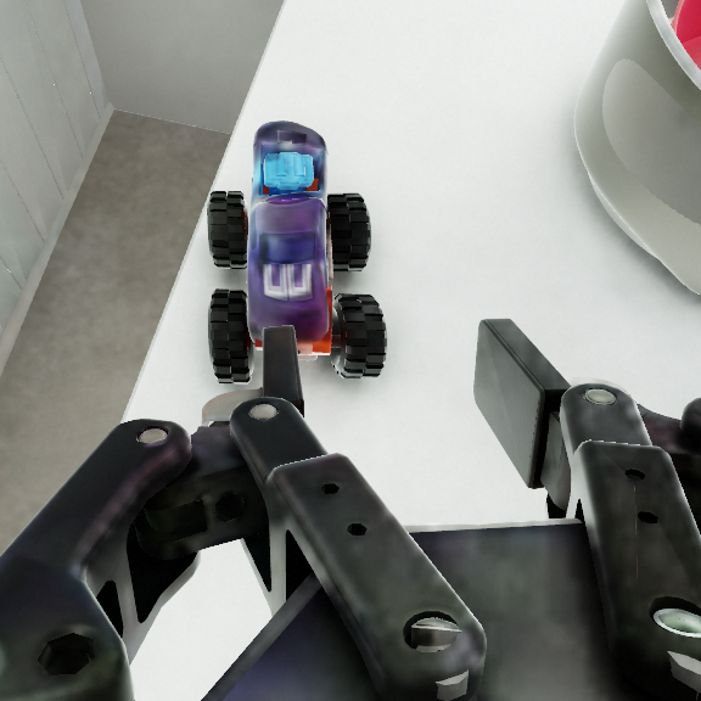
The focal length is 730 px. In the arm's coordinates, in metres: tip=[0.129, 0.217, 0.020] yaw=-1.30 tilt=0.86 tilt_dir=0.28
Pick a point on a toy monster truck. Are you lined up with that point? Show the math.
Toy monster truck: at (284, 259)
Spot straight below the gripper: (352, 446)
Offset right in the picture ≈ -0.021 m
Offset up in the picture ≈ 0.045 m
Picture right, in the arm's axes = (cos(yaw), sin(yaw)) = (cos(-1.30), sin(-1.30)) = (0.267, -0.964)
Picture up, in the arm's axes = (-sin(yaw), cos(yaw)) = (0.964, 0.267)
Move = offset right × picture right + offset up × picture up = -0.021 × (0.267, -0.964) + 0.045 × (0.964, 0.267) = (0.038, 0.032) m
Target = tip + move = (0.129, 0.217) + (0.038, 0.032) = (0.167, 0.249) m
Length of the move = √(0.038² + 0.032²) = 0.050 m
Lined up (within 0.02 m)? 0.050 ≥ 0.02, so no
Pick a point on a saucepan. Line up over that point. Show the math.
Saucepan: at (690, 161)
Spot straight below the gripper: (352, 446)
Offset right in the picture ≈ 0.100 m
Offset up in the picture ≈ 0.066 m
Picture right, in the arm's axes = (cos(yaw), sin(yaw)) = (cos(-1.30), sin(-1.30)) = (0.267, -0.964)
Picture up, in the arm's axes = (-sin(yaw), cos(yaw)) = (0.964, 0.267)
Move = offset right × picture right + offset up × picture up = 0.100 × (0.267, -0.964) + 0.066 × (0.964, 0.267) = (0.090, -0.079) m
Target = tip + move = (0.129, 0.217) + (0.090, -0.079) = (0.219, 0.138) m
Length of the move = √(0.090² + (-0.079)²) = 0.120 m
Lined up to begin with (within 0.02 m)? 0.120 ≥ 0.02, so no
